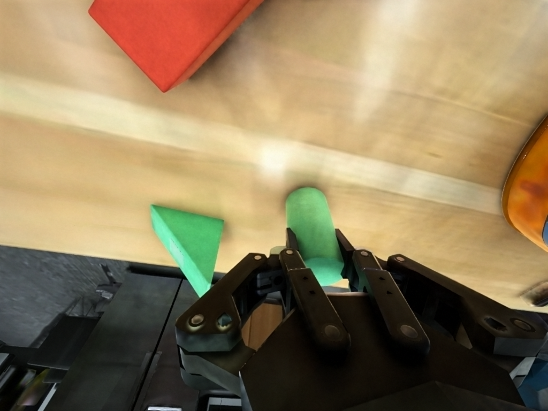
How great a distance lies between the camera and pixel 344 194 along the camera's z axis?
0.195 m

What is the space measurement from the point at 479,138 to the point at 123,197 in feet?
1.011

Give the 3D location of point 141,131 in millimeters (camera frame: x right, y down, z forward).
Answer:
(-100, -55, 155)

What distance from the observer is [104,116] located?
14.8 centimetres

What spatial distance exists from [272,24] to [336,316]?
0.149m

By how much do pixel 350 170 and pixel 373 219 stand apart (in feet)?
0.232

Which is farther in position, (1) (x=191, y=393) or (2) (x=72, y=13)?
(1) (x=191, y=393)

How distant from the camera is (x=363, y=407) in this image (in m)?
0.038

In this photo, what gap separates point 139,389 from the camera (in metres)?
1.396

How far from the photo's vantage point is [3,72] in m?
0.130

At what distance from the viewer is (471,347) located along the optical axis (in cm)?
7.7

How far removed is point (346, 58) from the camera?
4.97 inches

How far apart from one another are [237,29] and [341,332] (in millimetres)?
156

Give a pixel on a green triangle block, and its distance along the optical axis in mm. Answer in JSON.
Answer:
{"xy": [196, 249], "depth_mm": 181}

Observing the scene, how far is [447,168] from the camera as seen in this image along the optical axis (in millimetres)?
177

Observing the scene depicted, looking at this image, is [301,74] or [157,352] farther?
[157,352]

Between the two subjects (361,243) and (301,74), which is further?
(361,243)

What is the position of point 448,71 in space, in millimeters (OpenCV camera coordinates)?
(111, -85, 131)
